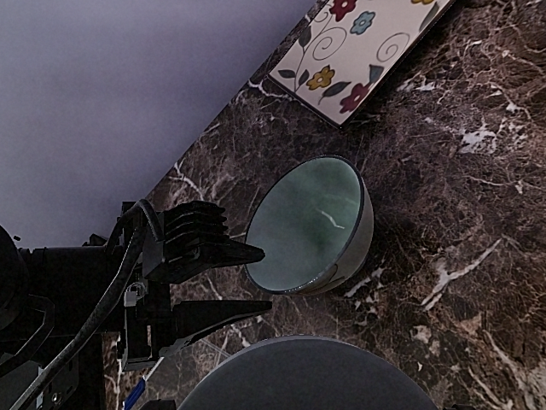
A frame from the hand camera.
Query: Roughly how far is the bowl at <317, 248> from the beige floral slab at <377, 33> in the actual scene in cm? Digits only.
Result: 26.0
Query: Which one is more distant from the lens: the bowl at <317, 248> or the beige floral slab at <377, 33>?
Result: beige floral slab
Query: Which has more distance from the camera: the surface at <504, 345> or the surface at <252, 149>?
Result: surface at <252, 149>
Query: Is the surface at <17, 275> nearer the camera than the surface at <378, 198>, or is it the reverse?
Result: surface at <17, 275>
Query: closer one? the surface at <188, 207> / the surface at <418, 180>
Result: surface at <188, 207>
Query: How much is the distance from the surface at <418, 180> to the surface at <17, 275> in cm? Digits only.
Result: 30.7
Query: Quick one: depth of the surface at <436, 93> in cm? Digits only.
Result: 47.0
